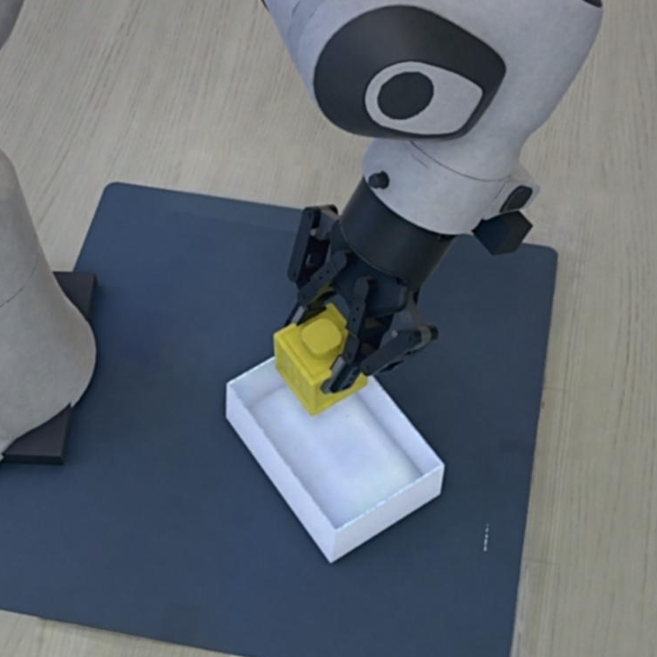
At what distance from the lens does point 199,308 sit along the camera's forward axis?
3.363 feet

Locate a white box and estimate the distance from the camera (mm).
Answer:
[336,450], 950 mm

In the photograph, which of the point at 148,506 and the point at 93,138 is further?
the point at 93,138

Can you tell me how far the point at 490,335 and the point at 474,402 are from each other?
0.065 meters

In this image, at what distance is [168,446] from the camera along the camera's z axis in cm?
95.5

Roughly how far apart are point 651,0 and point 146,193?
535mm

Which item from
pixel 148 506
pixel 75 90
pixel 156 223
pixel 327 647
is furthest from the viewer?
pixel 75 90

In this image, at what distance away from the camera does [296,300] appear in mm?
1029

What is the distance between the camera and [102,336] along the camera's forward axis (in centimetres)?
101.1

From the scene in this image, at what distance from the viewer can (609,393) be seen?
38.56 inches

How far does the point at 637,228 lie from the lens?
106.9cm

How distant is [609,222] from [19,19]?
1.973 feet

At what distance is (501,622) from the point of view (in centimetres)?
87.7

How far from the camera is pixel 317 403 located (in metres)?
0.923

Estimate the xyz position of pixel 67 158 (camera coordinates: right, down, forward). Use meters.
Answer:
(-0.235, -0.152, 1.117)

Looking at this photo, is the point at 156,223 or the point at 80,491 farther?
the point at 156,223

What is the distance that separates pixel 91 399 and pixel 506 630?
365 mm

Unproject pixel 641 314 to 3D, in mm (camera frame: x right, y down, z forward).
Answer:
(257, -11, 1020)
